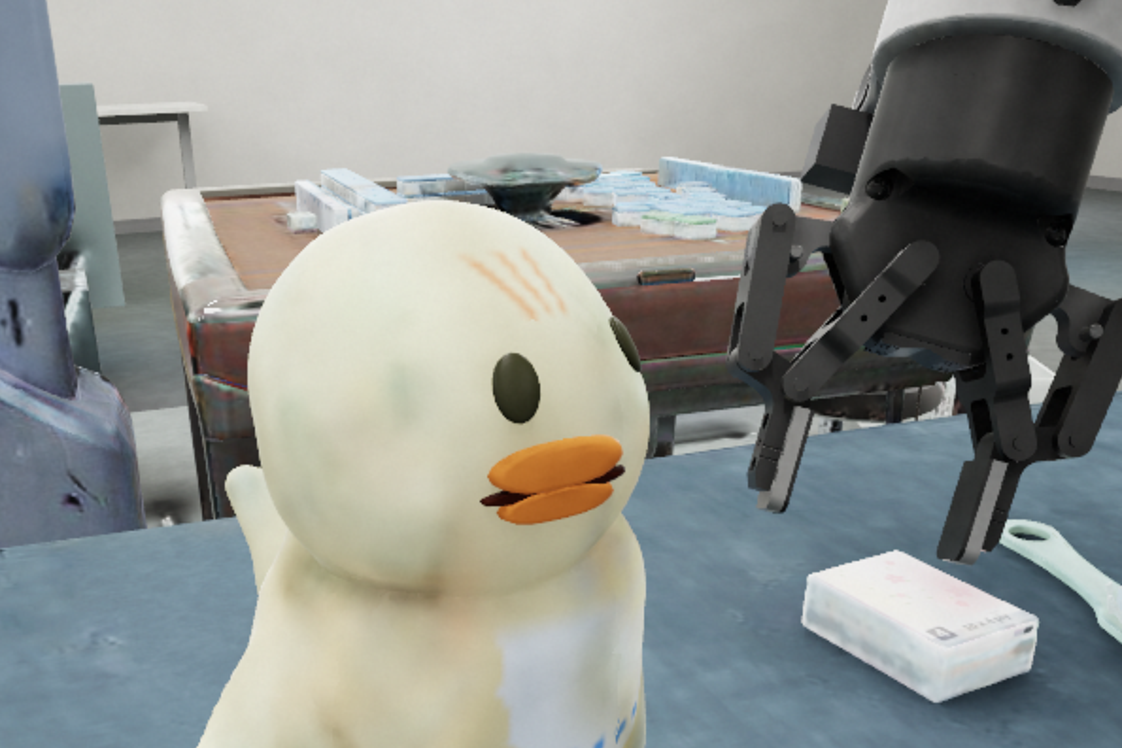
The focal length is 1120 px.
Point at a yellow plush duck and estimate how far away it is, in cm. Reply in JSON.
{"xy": [452, 495], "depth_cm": 22.9}
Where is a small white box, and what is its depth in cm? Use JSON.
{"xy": [911, 631], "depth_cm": 42.1}
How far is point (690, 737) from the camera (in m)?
0.404
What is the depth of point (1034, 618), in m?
0.426
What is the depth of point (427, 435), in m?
0.225
